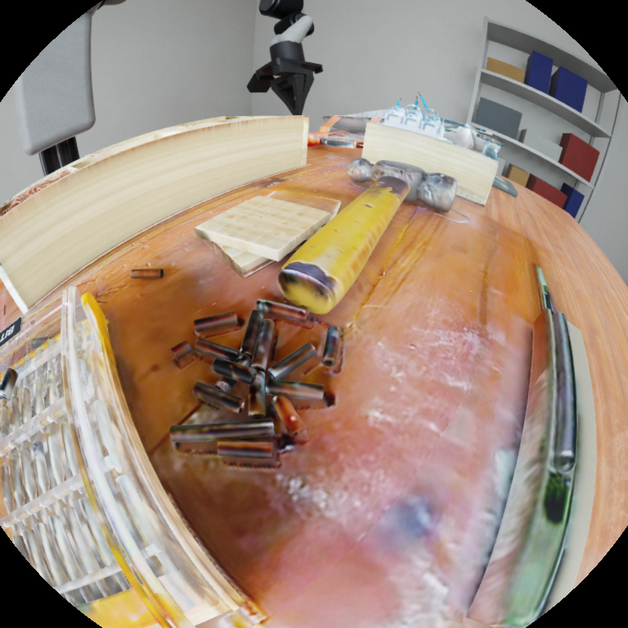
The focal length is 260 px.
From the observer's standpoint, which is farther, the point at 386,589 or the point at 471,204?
the point at 471,204

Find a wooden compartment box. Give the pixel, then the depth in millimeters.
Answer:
(183, 157), 146 millimeters

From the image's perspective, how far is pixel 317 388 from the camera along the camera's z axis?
0.244 feet

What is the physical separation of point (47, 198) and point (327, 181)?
0.228 meters

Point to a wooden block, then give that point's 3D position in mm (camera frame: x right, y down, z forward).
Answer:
[255,232], at (-30, -41, 125)

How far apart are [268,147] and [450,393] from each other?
0.802ft

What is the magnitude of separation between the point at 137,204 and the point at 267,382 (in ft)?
0.498

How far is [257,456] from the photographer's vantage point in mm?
60

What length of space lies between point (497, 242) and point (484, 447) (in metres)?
0.182

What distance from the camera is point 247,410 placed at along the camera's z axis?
7.3 cm

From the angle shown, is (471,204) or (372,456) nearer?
(372,456)

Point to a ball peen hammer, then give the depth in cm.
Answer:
(347,235), 11.3 cm

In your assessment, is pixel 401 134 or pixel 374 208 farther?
pixel 401 134

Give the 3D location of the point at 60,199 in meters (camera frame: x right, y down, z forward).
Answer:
(-0.142, -0.064, 0.086)

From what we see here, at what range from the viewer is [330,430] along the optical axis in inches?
2.79

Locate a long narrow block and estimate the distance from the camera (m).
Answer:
(562, 363), 0.067 m

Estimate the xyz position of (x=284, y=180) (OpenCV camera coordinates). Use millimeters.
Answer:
(-27, -126, 223)

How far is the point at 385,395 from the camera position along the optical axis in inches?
3.14

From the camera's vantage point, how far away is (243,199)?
0.606 ft

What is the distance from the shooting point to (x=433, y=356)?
92 mm

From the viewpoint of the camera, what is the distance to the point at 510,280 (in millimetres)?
138
